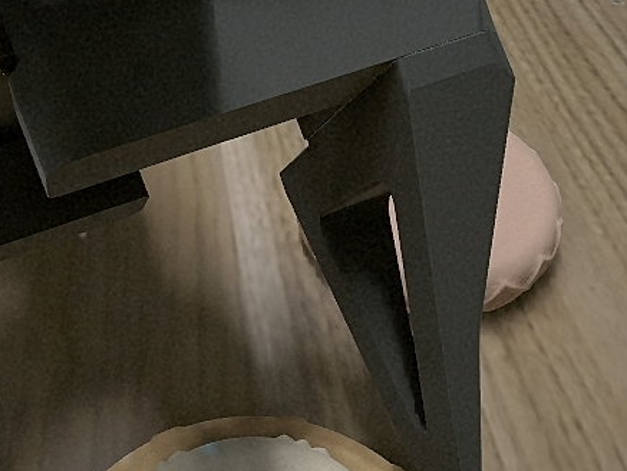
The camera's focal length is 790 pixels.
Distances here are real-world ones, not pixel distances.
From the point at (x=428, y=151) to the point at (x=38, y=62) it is 5.6 cm.
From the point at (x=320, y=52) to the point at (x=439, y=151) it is 2.3 cm.
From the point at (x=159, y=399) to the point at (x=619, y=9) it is 23.3 cm.
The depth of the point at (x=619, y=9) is 31.5 cm.
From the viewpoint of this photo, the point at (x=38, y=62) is 10.1 cm away.
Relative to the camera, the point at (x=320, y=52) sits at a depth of 11.5 cm.
